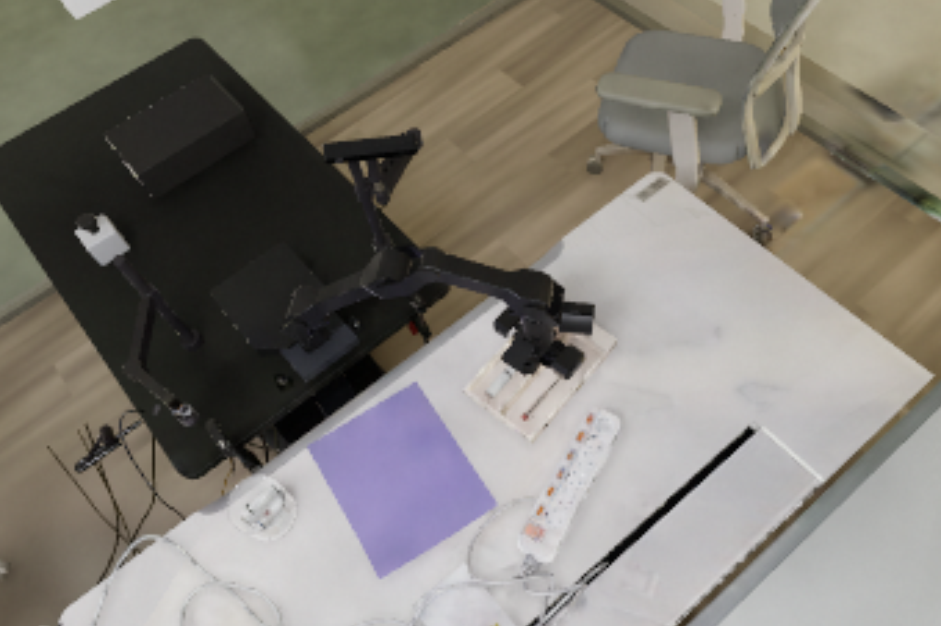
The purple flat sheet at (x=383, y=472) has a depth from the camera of five feet.
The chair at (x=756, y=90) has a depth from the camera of six feet.
